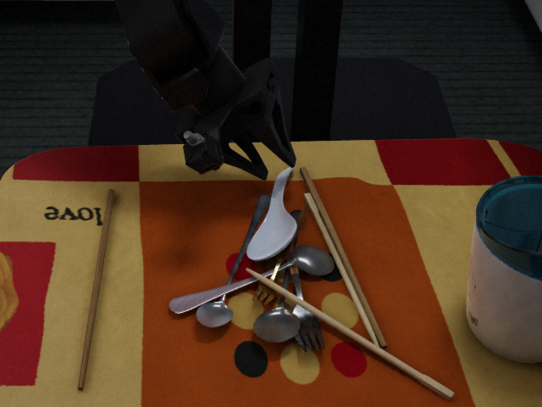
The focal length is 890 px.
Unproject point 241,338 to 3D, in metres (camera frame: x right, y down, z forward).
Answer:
(-0.026, 0.118, 0.776)

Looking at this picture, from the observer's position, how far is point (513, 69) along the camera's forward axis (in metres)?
2.084

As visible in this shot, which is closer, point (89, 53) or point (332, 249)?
point (332, 249)

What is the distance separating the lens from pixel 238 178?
93.6 centimetres

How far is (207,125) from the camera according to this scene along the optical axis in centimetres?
81.5

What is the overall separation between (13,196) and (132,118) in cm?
59.2

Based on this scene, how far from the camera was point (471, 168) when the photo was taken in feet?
3.153

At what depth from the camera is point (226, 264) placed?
0.843 meters

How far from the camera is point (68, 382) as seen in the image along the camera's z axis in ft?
2.414

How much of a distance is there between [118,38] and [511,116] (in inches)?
36.60

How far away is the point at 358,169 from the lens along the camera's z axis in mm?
954

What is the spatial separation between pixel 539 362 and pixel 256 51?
62.3cm

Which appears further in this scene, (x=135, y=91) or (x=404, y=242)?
(x=135, y=91)

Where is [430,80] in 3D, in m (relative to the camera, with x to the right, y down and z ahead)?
(0.285, -0.219, 1.590)

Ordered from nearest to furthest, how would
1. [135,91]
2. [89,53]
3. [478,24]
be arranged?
[135,91], [89,53], [478,24]

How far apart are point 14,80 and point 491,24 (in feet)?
3.826

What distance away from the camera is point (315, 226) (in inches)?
34.84

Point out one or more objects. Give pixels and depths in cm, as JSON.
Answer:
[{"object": "white spoon", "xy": [264, 245], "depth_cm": 85.6}, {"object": "brown chopstick", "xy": [94, 304], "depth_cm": 79.2}, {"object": "silver spoon", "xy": [288, 326], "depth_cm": 77.8}, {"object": "fork", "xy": [310, 322], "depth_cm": 79.0}]
